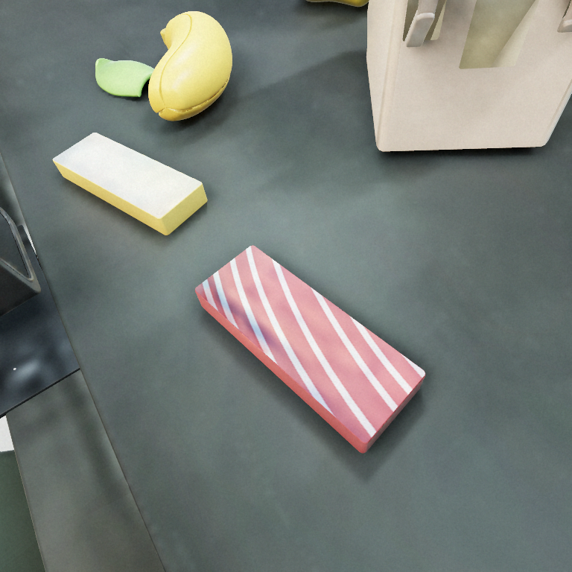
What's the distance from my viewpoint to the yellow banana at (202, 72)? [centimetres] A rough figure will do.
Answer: 21cm.
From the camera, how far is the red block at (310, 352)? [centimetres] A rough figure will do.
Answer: 13cm.
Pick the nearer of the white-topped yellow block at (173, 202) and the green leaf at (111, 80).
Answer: The white-topped yellow block.
